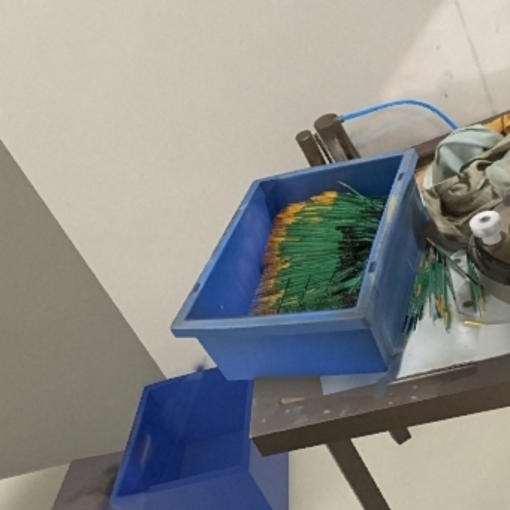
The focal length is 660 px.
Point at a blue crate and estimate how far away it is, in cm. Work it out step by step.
Position in the image: (217, 314)
Opposite edges: (201, 271), (415, 259)
Apparent size = √((415 − 201)² + (271 − 259)²) = 214 px
Real size ≈ 35.0 cm
Distance from the camera = focal length × real size / apparent size = 660 × 35.0 / 214 = 107.9 cm
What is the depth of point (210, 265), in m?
1.140
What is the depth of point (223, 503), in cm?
163.8
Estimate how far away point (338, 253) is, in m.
1.162
